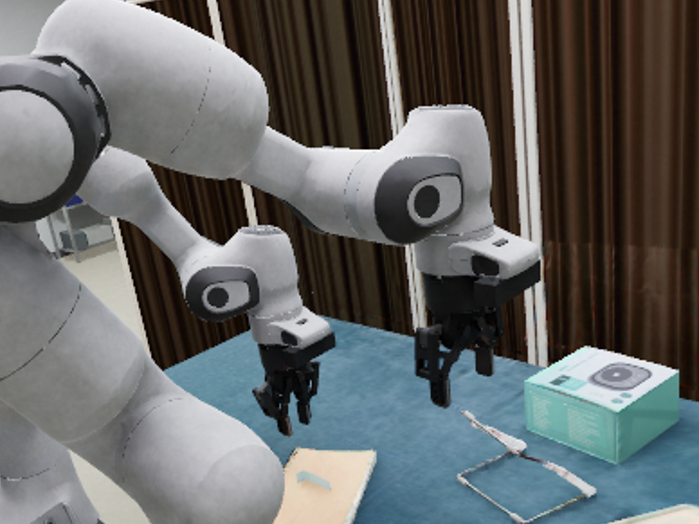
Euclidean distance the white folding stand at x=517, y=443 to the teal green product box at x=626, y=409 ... 17.3 cm.
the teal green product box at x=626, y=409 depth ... 109.2 cm.
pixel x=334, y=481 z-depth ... 112.2 cm.
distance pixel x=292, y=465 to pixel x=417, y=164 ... 70.3 cm.
